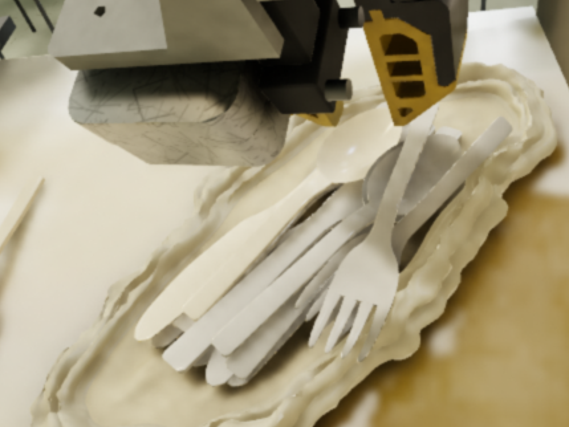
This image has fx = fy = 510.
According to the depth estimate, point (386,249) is 19.1 cm from the camera.
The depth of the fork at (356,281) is 18.9 cm.
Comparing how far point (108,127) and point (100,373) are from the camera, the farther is point (100,373).
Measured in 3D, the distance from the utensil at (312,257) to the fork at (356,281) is 1.9 cm.
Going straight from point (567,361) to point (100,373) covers 17.0 cm.
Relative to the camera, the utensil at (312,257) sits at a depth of 19.5 cm.
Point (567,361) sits 16.6 cm from the camera.
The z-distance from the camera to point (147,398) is 19.0 cm.
